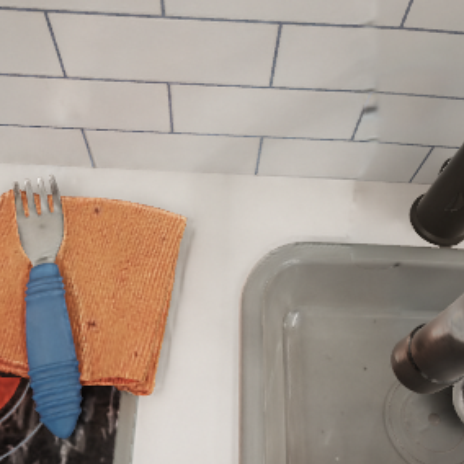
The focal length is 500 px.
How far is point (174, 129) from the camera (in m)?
0.275
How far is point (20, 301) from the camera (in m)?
0.253
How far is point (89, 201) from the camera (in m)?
0.282
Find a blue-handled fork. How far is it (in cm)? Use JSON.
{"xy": [61, 388], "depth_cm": 22.8}
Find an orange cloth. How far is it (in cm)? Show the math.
Location: (110, 293)
Edge pixels: (90, 385), (125, 201)
Size in pixels = sqrt((125 - 90)^2 + (385 - 201)^2) = 187 px
Real size ≈ 10.3 cm
Distance = focal length * real size / size in pixels = 500 * 10.3 / 187 = 27.5 cm
